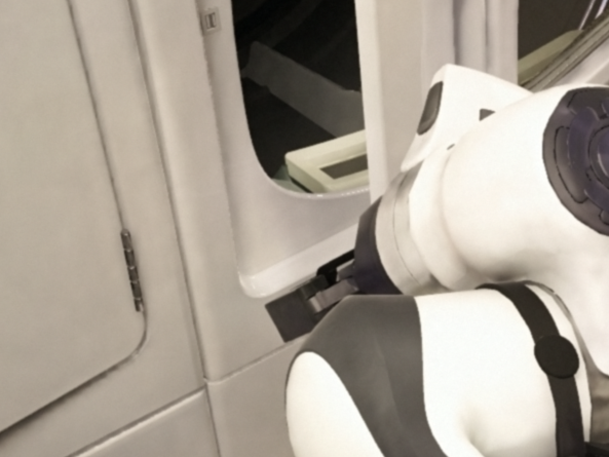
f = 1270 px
closest to lens, the point at [370, 451] or the point at [423, 126] = point at [370, 451]
depth reading for the point at [565, 102] (centimeters) = 52.2
the point at [381, 301] camera distance (centimeters) = 53.2
direct distance the point at [370, 451]–the point at [538, 362] (centimeters) = 8.2
the point at [511, 232] depth value (centimeters) = 53.7
the point at [538, 362] camera depth (centimeters) = 51.9
the point at [600, 412] camera distance (centimeters) = 52.6
